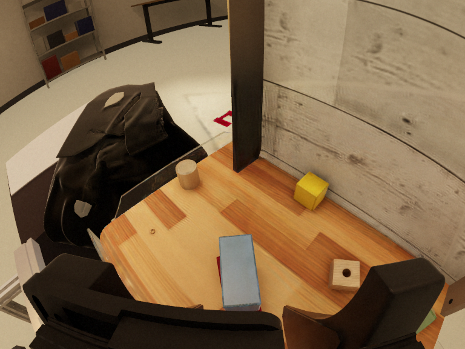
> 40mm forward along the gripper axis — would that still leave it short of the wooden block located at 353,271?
Yes.
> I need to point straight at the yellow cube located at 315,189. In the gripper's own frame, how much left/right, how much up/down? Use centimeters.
Shift 8cm to the right and 4cm up.
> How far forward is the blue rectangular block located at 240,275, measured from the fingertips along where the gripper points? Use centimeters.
Approx. 3cm.
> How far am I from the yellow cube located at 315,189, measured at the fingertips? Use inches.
My estimate: 6in.
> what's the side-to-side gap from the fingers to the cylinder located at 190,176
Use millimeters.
68mm to the left or so.
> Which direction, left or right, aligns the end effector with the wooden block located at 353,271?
Right, as far as I can tell.
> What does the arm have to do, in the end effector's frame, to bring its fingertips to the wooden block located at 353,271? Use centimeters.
You'd move 11cm to the right, 2cm down and 6cm forward.
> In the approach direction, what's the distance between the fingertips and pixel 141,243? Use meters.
Approximately 0.10m.
